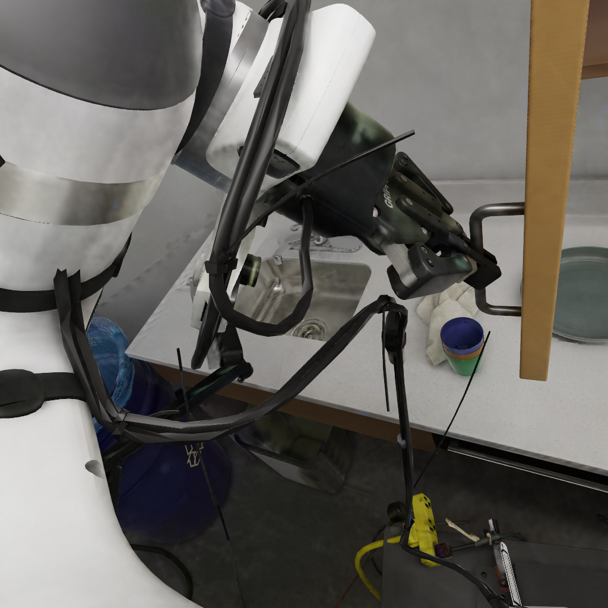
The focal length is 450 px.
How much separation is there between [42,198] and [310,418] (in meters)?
1.089

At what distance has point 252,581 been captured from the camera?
5.260 feet

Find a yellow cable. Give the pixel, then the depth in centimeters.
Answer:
(373, 546), 80.8 centimeters

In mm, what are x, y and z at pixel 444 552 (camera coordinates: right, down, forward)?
(222, 393, 712)

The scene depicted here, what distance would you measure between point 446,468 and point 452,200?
0.990 metres

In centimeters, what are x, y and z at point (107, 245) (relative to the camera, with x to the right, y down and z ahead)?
(-7.6, -2.3, 17.3)

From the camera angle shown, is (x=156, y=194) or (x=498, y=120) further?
(x=156, y=194)

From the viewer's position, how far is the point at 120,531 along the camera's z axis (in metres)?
0.149

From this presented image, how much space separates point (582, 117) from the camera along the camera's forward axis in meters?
0.926

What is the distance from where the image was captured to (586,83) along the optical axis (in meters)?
0.877

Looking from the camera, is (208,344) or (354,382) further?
(354,382)

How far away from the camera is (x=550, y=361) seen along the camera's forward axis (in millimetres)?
870

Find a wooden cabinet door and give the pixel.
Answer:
(545, 142)

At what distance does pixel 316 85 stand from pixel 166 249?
1565 millimetres

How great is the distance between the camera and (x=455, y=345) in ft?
2.981

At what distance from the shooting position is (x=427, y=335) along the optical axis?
39.40 inches

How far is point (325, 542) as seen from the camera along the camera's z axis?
160.9 cm

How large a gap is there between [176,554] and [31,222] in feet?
6.385

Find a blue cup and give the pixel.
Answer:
[460, 333]

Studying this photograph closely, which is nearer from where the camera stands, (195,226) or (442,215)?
(442,215)
